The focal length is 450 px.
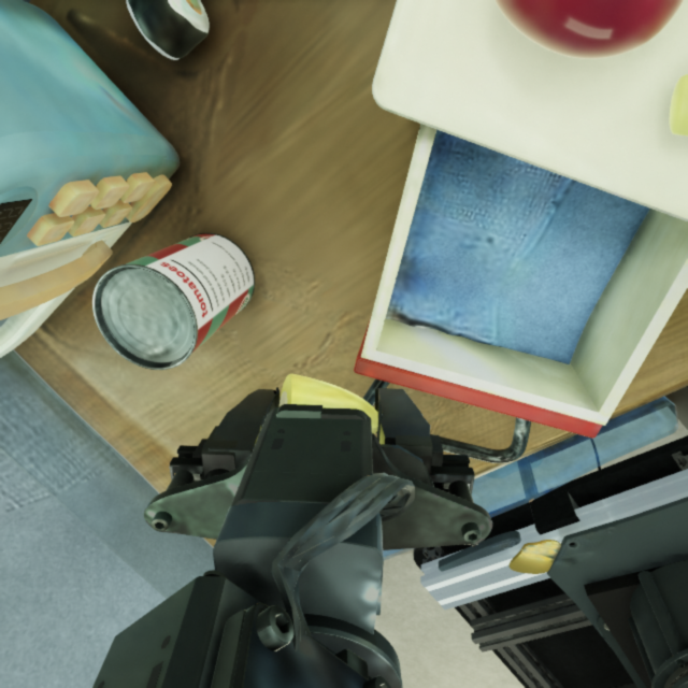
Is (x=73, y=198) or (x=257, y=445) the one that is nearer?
(x=257, y=445)

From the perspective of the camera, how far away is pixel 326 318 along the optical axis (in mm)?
296

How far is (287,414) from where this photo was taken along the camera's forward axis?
115 mm

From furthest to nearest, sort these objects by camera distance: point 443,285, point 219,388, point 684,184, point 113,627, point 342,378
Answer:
point 113,627 → point 219,388 → point 342,378 → point 443,285 → point 684,184

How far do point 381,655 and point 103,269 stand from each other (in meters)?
0.307

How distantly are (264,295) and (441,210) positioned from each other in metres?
0.134

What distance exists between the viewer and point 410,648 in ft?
4.831

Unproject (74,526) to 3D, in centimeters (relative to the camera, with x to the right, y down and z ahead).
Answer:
(-23.6, 16.0, 39.3)

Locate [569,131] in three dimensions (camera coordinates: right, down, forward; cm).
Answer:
(7.1, -6.7, 14.1)

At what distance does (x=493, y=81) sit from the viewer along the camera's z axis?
139 millimetres

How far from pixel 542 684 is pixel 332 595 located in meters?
0.504

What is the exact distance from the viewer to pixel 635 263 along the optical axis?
0.197 meters

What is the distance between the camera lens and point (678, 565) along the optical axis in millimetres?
310

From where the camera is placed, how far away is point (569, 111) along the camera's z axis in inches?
5.46

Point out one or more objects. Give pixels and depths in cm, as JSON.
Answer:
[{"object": "open drawer", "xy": [644, 267], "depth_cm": 19.0}]

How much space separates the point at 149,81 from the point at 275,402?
0.206m

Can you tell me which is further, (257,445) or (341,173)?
(341,173)

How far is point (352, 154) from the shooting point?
25.0cm
